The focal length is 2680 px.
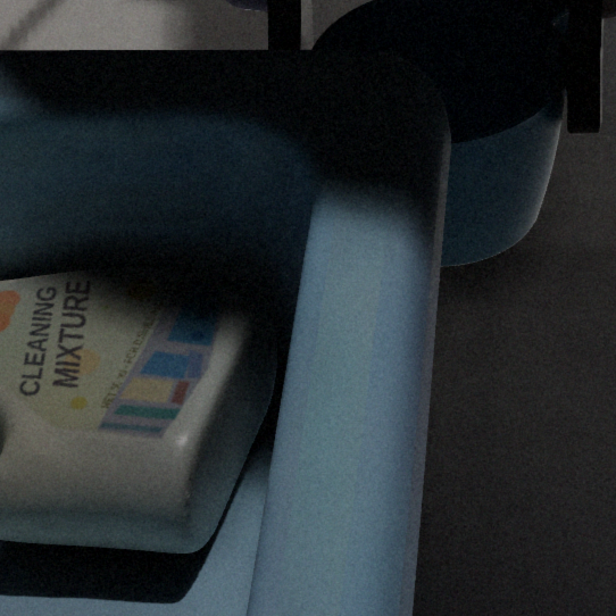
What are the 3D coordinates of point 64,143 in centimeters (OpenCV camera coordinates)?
(-4.8, -3.2, 52.7)

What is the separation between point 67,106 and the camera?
1.721 feet

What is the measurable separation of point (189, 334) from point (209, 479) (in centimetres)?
3.0

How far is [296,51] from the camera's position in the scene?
0.533 m

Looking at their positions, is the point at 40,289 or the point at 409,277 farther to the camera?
the point at 40,289

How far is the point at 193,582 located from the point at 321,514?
79mm

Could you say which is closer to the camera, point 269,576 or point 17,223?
point 269,576

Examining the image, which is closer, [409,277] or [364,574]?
[364,574]

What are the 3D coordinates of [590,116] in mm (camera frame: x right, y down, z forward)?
(62, -42, 586)

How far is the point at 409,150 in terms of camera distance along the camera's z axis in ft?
1.658

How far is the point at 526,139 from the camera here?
1.923 feet

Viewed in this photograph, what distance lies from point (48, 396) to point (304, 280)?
5.9 cm

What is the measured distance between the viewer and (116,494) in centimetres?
49.6

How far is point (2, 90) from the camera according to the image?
530mm

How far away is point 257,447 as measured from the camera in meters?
0.532

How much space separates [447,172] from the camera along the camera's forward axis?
0.519m

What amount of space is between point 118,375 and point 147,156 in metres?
0.046
